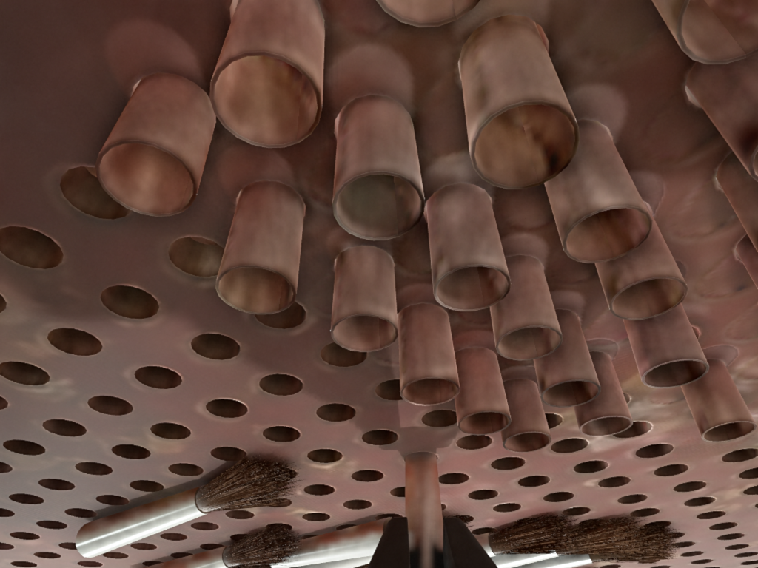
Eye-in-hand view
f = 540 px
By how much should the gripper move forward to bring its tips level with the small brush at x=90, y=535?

Around 2.4 centimetres.

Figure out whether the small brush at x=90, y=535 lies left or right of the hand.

Left.

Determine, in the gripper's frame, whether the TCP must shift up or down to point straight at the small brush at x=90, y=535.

Down.

